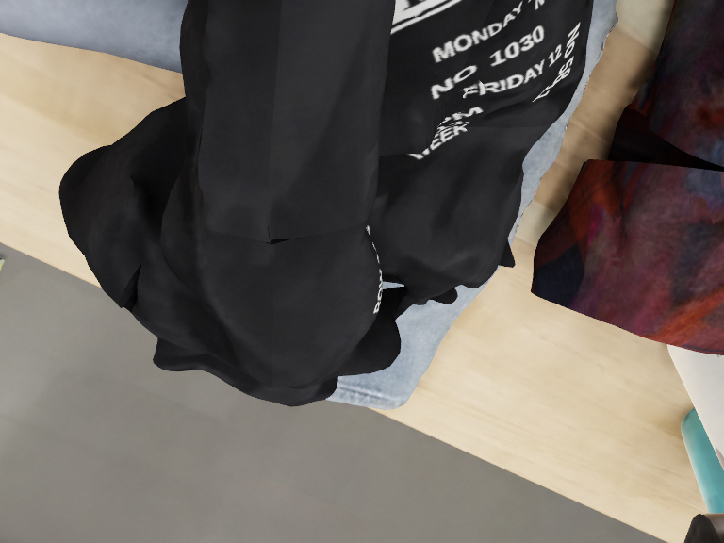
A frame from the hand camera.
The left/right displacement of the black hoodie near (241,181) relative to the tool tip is 2.6 centimetres to the left.
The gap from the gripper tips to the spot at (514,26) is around 19.3 centimetres.
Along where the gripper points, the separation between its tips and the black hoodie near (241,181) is 12.9 centimetres.
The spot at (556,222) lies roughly 35.4 centimetres from the fingertips.
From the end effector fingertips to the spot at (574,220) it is 33.7 centimetres.
